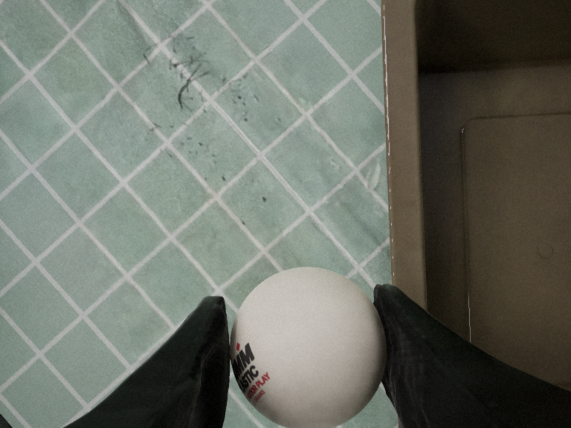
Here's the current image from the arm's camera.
does the spot at pixel <498, 59> exceed 15in in distance from the camera
Answer yes or no.
Answer: No
Figure out whether the white table tennis ball at <326, 335> or the spot at pixel <33, 148> is nearer the camera.
Answer: Closer: the white table tennis ball at <326, 335>
Quick one: depth of the spot at pixel <244, 196>?
Answer: Roughly 10.7in.
the depth at the spot at pixel <77, 52>?
Answer: It's 10.7in away.
What depth would a depth sensor at the camera report for the spot at pixel <227, 47>?
Answer: It's about 10.6in away.
